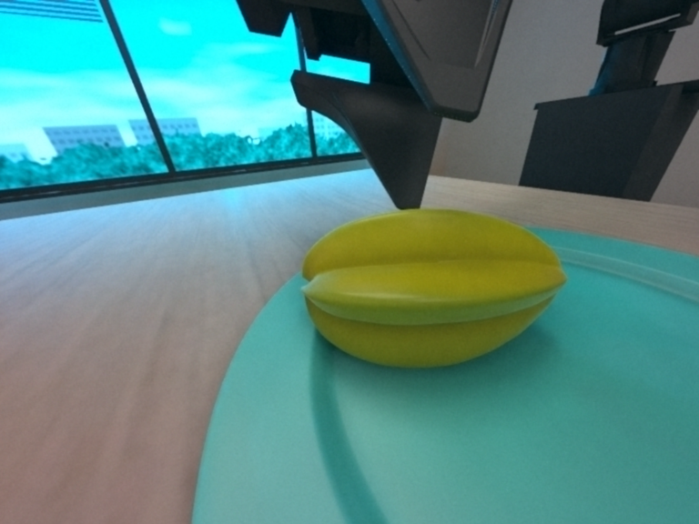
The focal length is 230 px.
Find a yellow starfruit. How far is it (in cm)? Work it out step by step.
Pixel: (491, 283)
Edges: (301, 288), (561, 288)
Span in pixels = 561 − 301 = 260 px
Real span ≈ 8.2 cm
Distance from the camera = focal length × real span / span in pixels = 230 × 8.2 / 260 = 7.3 cm
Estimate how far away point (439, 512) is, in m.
0.055
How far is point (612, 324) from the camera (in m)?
0.099
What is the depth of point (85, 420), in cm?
8.7
